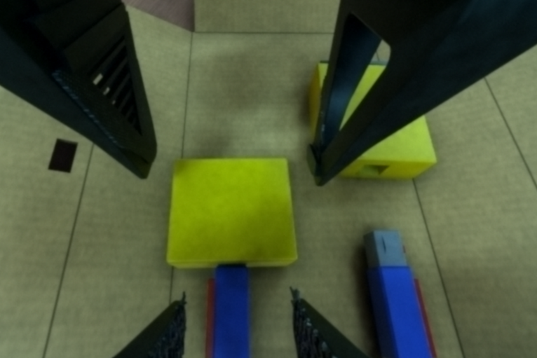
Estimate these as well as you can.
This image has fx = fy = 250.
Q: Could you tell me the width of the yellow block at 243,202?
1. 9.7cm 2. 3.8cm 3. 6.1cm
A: 3. 6.1cm
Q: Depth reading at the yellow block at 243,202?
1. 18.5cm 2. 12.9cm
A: 2. 12.9cm
